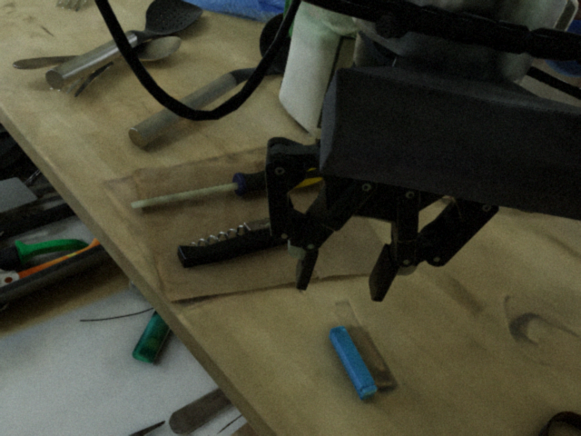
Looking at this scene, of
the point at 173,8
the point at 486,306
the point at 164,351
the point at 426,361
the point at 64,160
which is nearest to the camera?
the point at 426,361

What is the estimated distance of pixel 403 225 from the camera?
1.002ft

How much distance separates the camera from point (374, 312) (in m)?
0.429

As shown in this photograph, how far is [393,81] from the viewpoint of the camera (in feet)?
0.619

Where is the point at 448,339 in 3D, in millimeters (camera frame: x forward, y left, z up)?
(424, -129, -98)

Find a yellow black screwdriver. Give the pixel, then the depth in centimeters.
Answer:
[238, 184], 49.3 centimeters

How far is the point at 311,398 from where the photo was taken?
14.09 inches

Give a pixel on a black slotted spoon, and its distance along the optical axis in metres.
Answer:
(186, 10), 0.793 metres

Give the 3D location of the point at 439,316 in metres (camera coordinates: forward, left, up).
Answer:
(0.441, -0.126, -0.083)

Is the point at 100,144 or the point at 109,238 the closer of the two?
the point at 109,238

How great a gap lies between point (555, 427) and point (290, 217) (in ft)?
0.833

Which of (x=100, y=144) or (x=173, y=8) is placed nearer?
(x=100, y=144)

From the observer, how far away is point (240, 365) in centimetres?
36.6

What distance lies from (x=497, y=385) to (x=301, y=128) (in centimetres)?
35.8

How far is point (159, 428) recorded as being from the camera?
1.684ft

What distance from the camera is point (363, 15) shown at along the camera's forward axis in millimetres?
212

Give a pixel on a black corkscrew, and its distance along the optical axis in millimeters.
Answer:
(246, 243), 437 millimeters

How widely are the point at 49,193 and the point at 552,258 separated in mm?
620

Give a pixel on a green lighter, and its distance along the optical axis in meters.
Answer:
[152, 335], 0.575 meters

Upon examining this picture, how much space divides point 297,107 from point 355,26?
140 mm

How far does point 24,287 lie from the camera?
1.873 feet
